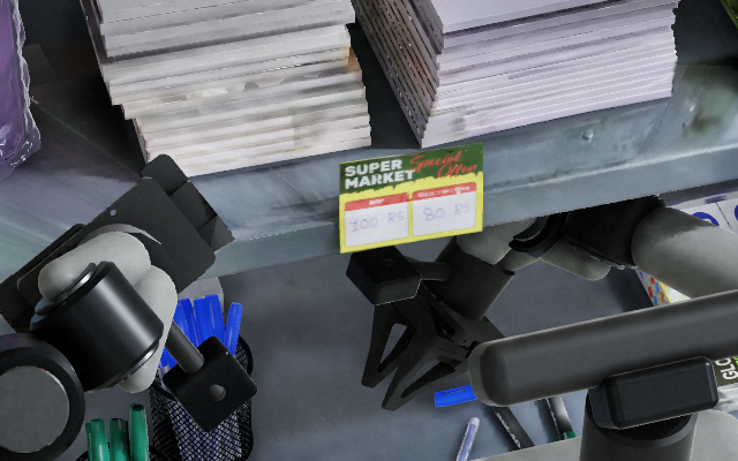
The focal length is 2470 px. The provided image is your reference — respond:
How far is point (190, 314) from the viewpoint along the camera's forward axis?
1970mm

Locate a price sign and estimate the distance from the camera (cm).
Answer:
(396, 204), 166.2 cm

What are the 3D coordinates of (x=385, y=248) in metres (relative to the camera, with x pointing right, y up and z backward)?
(0.013, -0.014, -1.869)

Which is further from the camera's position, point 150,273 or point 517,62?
point 517,62

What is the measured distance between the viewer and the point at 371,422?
2.042 m

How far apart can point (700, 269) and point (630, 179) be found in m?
0.117

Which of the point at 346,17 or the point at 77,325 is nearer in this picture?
the point at 77,325

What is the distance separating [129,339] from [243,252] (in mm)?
339

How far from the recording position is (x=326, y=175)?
169.0 centimetres

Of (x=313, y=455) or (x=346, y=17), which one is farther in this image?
(x=313, y=455)

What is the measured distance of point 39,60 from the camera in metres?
1.776

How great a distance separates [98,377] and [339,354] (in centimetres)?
78.4

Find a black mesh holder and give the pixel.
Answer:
(171, 447)

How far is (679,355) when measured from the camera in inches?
50.55

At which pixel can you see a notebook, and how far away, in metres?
[450,40], 1.634 metres

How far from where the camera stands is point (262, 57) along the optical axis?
167.2cm

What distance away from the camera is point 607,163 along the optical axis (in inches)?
66.94

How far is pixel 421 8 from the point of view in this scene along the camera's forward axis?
1668 millimetres

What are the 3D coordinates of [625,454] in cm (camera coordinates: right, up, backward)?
(13.5, -11.8, -129.9)

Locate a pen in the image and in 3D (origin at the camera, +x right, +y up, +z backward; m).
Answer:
(552, 402), at (0.152, -0.143, -2.044)
